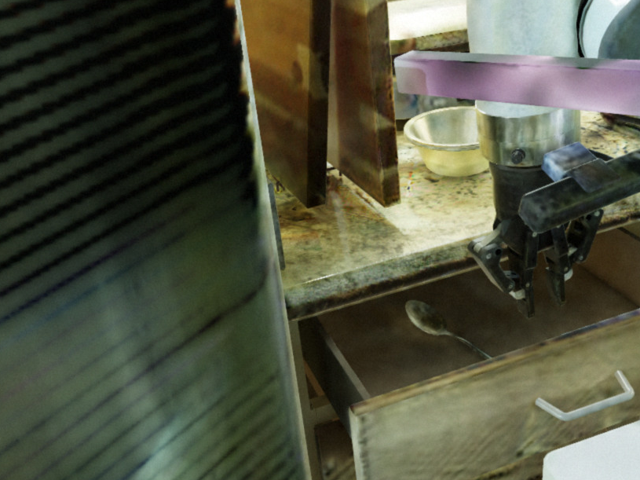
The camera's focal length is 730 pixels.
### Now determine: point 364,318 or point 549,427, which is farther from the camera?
The farther one is point 364,318.

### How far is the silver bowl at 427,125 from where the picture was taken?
0.996 metres.

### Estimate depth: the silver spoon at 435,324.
0.955 metres.

